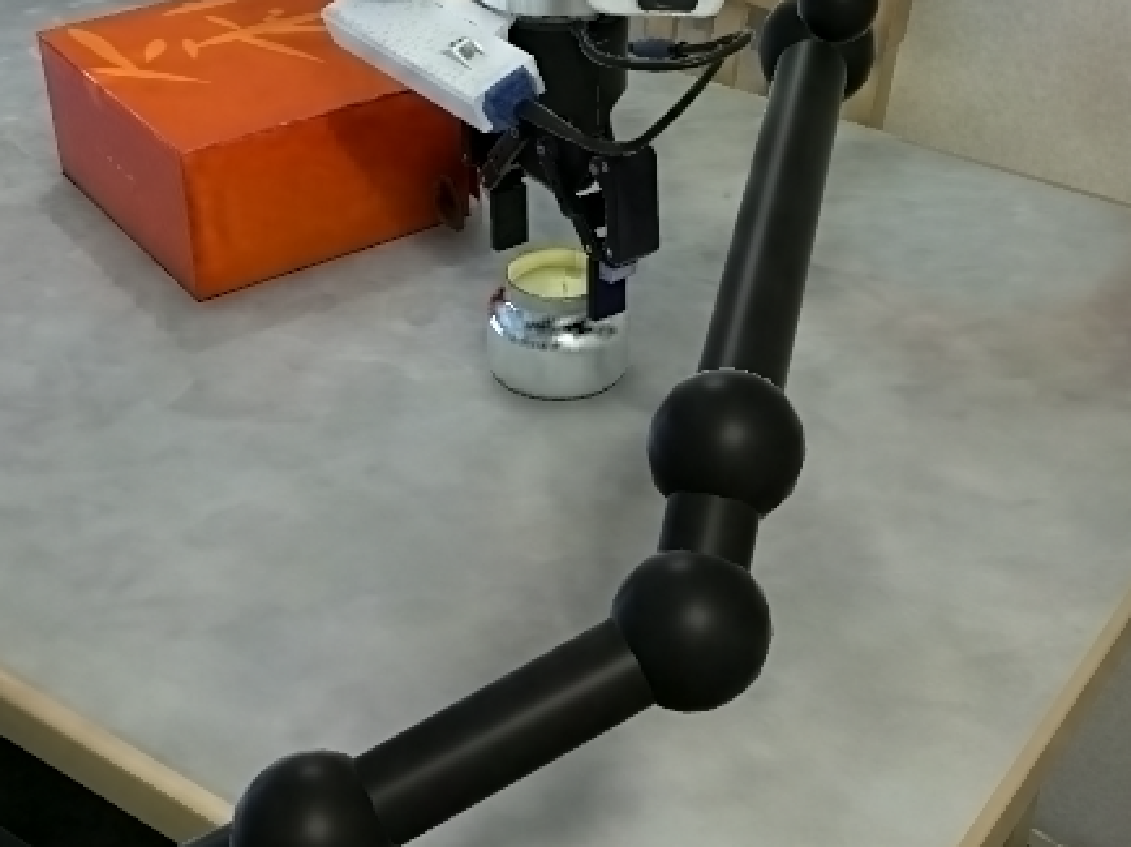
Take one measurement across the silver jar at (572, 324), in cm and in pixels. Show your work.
Physical span ≈ 8.0 cm
Edge pixels: (487, 324), (630, 324)
Span in the image = 630 − 487 = 143 px
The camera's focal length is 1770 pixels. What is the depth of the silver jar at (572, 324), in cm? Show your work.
Depth = focal length × physical span / span in the image = 1770 × 8.0 / 143 = 99.0 cm
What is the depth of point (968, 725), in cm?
78.4
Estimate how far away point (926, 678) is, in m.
0.809
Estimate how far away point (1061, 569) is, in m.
0.876
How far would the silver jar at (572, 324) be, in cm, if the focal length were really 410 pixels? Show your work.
Depth = focal length × physical span / span in the image = 410 × 8.0 / 143 = 22.9 cm
